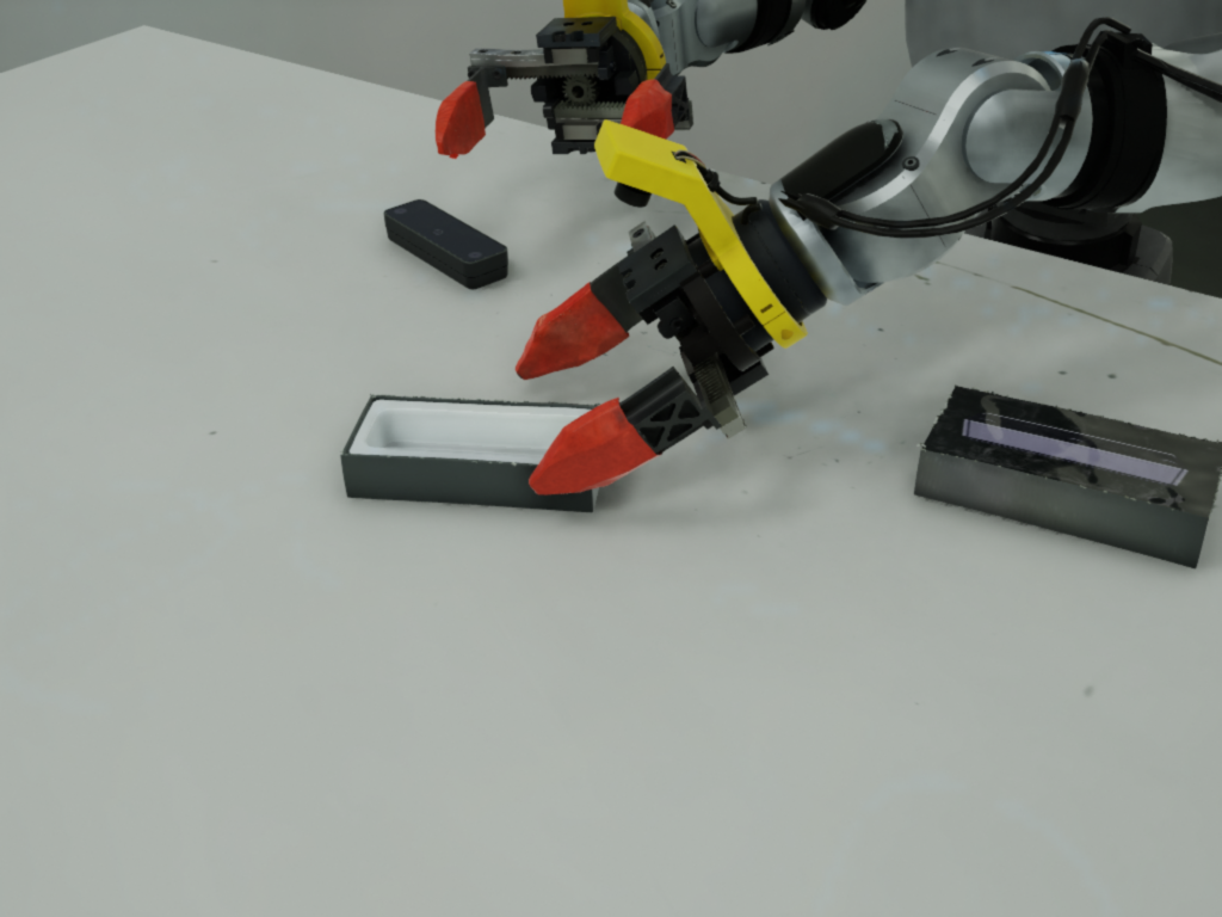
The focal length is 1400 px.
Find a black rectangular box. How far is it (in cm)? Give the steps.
Location: (1040, 453)
Edges: (930, 431), (1214, 506)
Size in the image = √((1214 - 930)² + (506 - 431)²) = 294 px
True size ≈ 11.1 cm
Depth = focal length · true size / size in the image = 1400 · 11.1 / 294 = 52.9 cm
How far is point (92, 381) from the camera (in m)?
0.68
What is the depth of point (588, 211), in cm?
82.4
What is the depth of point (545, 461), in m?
0.56
